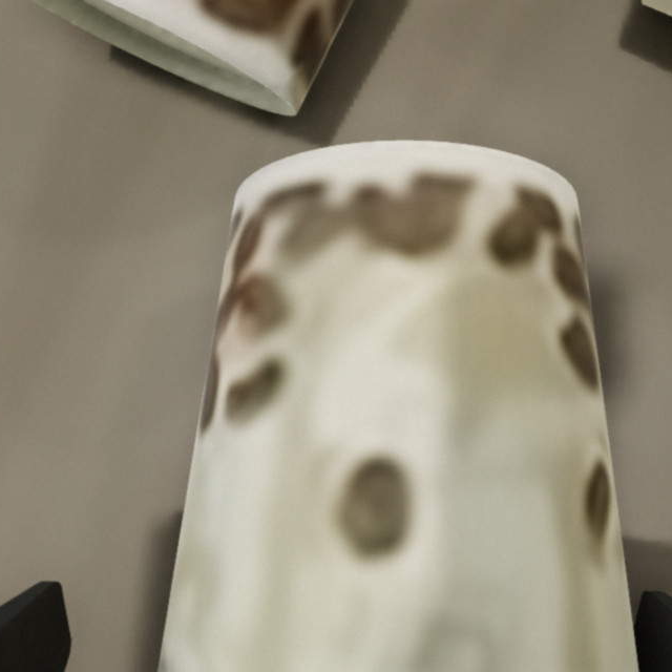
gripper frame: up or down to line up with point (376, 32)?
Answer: up
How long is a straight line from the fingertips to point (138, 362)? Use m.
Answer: 0.08 meters
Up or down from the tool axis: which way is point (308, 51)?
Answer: up
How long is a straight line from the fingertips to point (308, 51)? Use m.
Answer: 0.09 meters
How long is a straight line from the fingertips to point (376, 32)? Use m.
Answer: 0.12 meters
